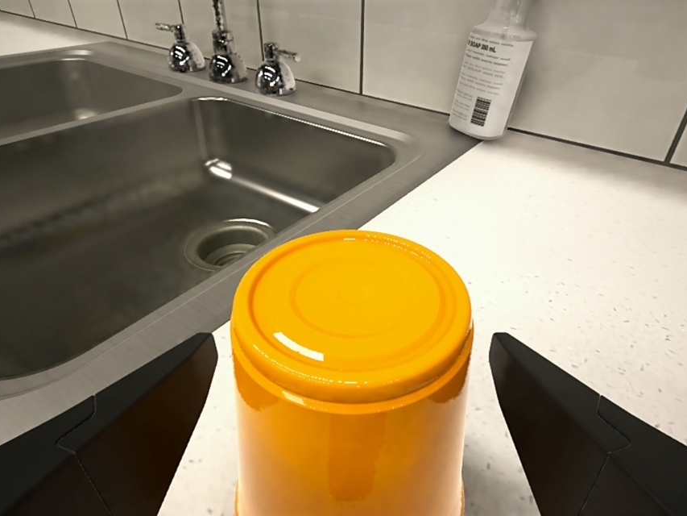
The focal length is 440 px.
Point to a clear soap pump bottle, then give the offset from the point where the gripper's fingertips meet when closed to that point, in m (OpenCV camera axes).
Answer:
(496, 48), offset (0.155, -0.239, 0.321)

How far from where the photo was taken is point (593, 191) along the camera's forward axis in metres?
0.413

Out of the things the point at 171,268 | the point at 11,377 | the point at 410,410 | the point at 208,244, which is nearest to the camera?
the point at 410,410

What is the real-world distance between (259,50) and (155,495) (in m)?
0.763

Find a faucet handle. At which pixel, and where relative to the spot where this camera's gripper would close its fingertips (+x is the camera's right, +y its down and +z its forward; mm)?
(275, 50), offset (-95, -308, 486)

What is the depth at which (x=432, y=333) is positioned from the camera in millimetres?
97

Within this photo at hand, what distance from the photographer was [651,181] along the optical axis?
1.412ft

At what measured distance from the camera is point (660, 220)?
369mm

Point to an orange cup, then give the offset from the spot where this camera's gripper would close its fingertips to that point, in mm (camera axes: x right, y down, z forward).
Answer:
(315,439), offset (-9, 14, -36)

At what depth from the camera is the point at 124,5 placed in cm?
91.5

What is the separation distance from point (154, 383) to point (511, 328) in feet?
0.717

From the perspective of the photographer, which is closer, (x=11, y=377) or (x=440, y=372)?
(x=440, y=372)

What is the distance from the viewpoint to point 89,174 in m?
0.578

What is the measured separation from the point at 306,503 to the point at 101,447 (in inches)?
1.86

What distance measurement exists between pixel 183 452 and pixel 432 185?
13.87 inches

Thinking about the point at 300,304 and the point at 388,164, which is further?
the point at 388,164

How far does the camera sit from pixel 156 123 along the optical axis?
626mm

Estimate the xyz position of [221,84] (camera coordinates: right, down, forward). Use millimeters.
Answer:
(-183, -263, 685)

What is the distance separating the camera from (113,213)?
1.987ft

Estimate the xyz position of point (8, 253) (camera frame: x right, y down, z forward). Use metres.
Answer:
(-0.379, -0.005, 0.527)
